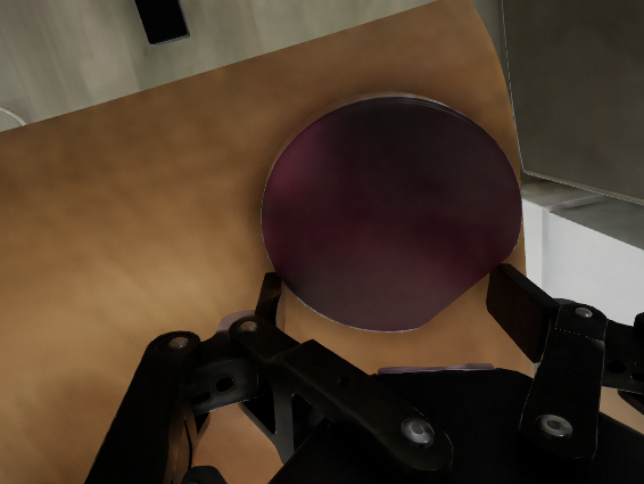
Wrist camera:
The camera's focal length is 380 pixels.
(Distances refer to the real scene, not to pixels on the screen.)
Distance (the spot at pixel [256, 262], the spot at pixel [630, 181]): 506 mm
the spot at pixel [181, 142] to the spot at pixel [341, 65] straight line: 72 mm
the spot at pixel [305, 388] depth value: 83 mm
viewer distance to the spot at pixel [630, 181]: 460 mm
less depth (the spot at pixel [638, 352] vs the spot at pixel [181, 142]): the spot at pixel [638, 352]
